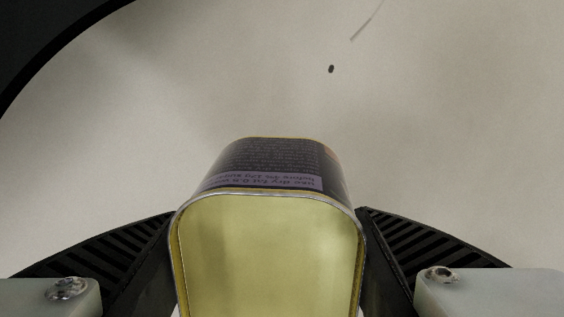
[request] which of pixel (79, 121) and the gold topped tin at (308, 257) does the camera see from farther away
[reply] Pixel (79, 121), by depth.
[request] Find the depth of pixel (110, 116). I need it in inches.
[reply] Close to 7.9 in.
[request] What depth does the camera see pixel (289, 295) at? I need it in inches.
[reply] I'd estimate 4.3 in.
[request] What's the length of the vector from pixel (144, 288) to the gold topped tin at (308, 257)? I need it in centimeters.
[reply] Approximately 4.4 cm.
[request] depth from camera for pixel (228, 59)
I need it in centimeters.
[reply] Approximately 21.5 cm.
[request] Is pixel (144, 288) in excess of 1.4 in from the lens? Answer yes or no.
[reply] yes
